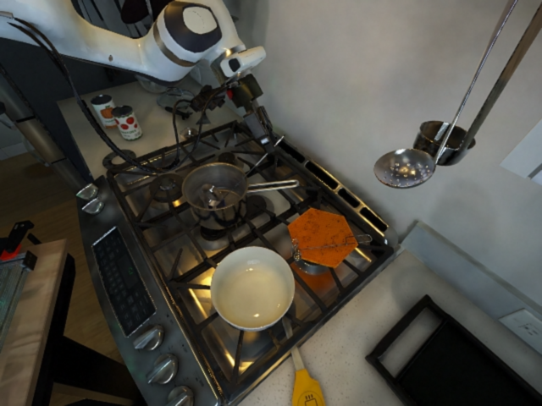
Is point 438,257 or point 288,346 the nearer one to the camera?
point 288,346

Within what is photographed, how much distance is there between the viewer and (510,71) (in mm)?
282

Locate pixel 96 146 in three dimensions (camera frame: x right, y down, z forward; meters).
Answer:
(-0.679, -0.219, 0.987)

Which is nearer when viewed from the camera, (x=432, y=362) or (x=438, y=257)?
(x=432, y=362)

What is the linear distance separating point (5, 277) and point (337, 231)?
0.850m

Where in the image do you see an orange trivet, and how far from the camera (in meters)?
(319,234), 0.695 meters

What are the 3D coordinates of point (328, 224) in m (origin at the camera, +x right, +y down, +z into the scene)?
(0.161, 0.061, 0.718)

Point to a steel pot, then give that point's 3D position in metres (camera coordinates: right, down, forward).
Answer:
(213, 172), at (-0.166, -0.087, 0.739)

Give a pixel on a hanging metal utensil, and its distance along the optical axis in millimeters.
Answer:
(461,146), 346 millimeters

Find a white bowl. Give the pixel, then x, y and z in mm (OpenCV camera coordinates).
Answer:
[267, 281], at (-9, 187, 607)

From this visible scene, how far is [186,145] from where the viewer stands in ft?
3.313

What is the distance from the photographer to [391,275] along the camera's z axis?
0.677 meters

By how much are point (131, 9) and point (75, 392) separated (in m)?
1.070

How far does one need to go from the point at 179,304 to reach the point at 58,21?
53.2 centimetres

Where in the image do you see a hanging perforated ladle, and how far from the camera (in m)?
(421, 158), 0.352 m

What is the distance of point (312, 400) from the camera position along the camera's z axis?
0.491 m

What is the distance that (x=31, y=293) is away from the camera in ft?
2.109

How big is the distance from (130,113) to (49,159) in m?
0.750

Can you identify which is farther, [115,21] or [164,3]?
[115,21]

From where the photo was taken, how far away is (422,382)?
19.98 inches

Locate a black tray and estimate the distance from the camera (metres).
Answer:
(475, 381), 0.512 metres

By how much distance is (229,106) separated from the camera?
3.936 ft

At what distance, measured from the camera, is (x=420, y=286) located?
25.97 inches
